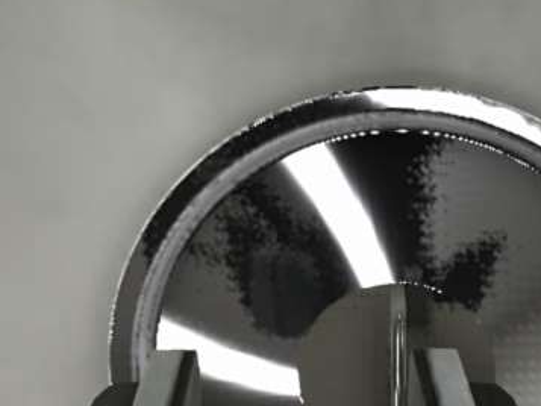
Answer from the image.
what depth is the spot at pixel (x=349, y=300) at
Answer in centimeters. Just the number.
20.0
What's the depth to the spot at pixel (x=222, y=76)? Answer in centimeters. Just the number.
19.6
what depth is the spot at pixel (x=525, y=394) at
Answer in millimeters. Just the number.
204
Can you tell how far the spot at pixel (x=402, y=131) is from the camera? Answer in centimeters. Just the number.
19.6
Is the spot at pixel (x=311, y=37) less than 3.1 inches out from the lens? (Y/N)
N
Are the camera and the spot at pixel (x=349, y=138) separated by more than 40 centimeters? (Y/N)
N
